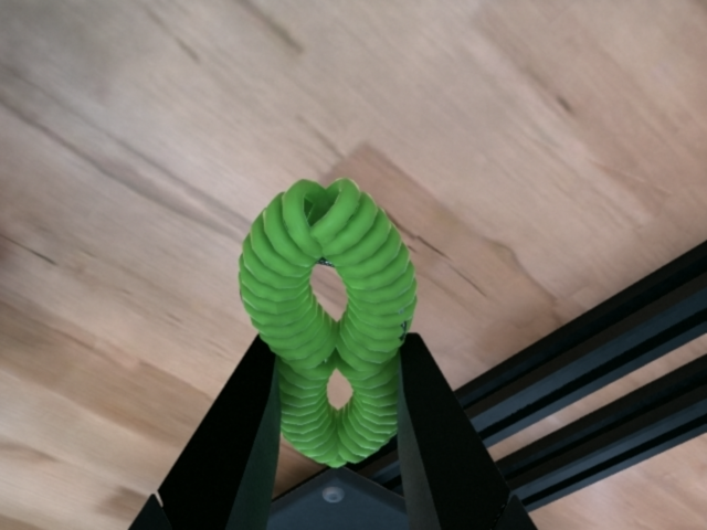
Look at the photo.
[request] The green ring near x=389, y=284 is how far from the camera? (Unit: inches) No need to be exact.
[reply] Roughly 4 in.
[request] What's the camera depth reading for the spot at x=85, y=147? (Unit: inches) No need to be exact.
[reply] Roughly 8 in.
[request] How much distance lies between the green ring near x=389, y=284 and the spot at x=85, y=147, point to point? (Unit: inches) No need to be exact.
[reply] Roughly 6 in.
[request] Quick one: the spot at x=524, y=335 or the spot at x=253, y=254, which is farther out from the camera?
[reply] The spot at x=524, y=335.
